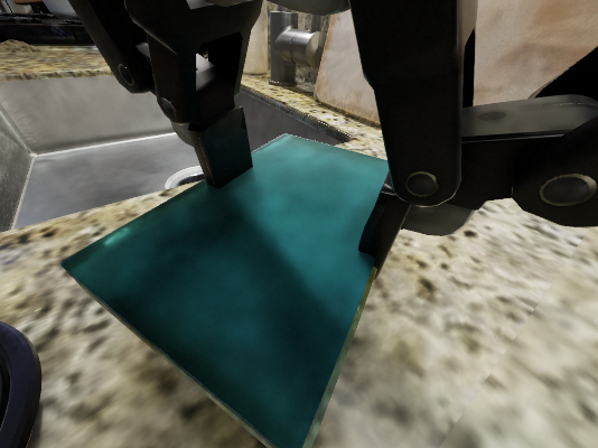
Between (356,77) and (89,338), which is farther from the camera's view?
(356,77)

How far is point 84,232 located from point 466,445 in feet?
0.608

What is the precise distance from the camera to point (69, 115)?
47.0cm

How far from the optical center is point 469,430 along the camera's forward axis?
0.077 metres

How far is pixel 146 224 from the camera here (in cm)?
7.4

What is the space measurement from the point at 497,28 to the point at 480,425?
0.839 feet

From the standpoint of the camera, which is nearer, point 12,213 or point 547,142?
point 547,142

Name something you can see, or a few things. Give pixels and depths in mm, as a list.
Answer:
- pale pan [65,11]: 681 mm
- tap faucet [281,76]: 418 mm

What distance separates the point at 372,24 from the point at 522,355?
0.125 m

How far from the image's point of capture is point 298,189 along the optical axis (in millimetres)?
95

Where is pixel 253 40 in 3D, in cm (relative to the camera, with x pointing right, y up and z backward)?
(-9.0, 35.8, -44.8)

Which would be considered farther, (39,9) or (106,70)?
(39,9)

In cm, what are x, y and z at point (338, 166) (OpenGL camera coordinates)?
(1.8, 2.8, -11.3)

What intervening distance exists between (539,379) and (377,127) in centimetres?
26.1

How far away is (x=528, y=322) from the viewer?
4.20 inches

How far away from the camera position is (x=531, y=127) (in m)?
0.039

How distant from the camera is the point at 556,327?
10.6 centimetres

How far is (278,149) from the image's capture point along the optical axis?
0.402ft
